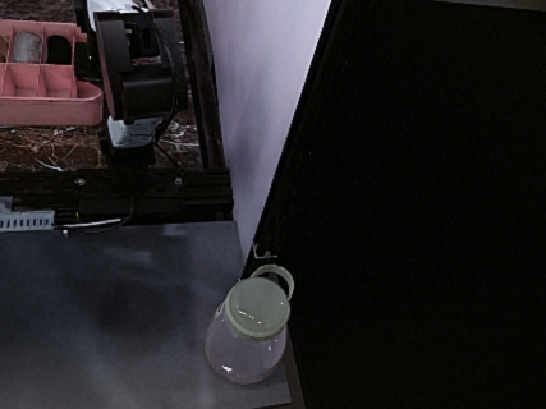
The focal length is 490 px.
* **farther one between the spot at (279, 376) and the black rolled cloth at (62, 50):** black rolled cloth at (62, 50)
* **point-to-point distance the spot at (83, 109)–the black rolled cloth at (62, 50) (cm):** 16.8
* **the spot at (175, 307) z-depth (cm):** 82.0
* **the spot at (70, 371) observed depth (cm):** 72.7
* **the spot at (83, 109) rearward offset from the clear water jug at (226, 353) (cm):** 26.3
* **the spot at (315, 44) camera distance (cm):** 51.8
